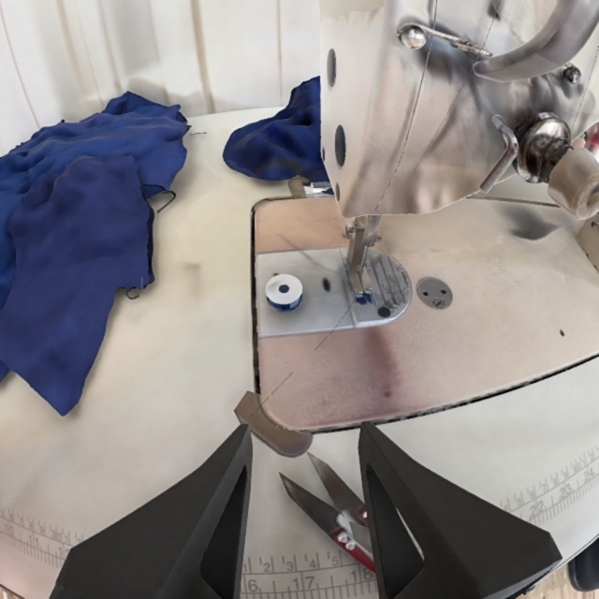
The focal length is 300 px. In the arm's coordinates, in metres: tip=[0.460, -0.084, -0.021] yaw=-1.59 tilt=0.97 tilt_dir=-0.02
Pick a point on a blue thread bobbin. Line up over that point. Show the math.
Blue thread bobbin: at (283, 288)
Going straight down, the gripper lands at: (304, 446)
Error right in the image ≈ -0.011 m
Error up in the image ≈ 0.088 m
Image right, in the arm's axes = (cos(yaw), sin(yaw)) = (cos(-1.59), sin(-1.59)) = (-0.019, -1.000)
Image up, in the arm's axes = (-sin(yaw), cos(yaw)) = (1.000, -0.019)
Move = error right × image right + error up × image up = -0.011 × (-0.019, -1.000) + 0.088 × (1.000, -0.019) = (0.088, 0.009) m
New position = tip + move = (0.460, -0.084) + (0.088, 0.009) = (0.548, -0.075) m
Length of the move = √(0.088² + 0.009²) = 0.088 m
Lined up before the move (within 0.02 m)? 0.088 ≥ 0.02, so no
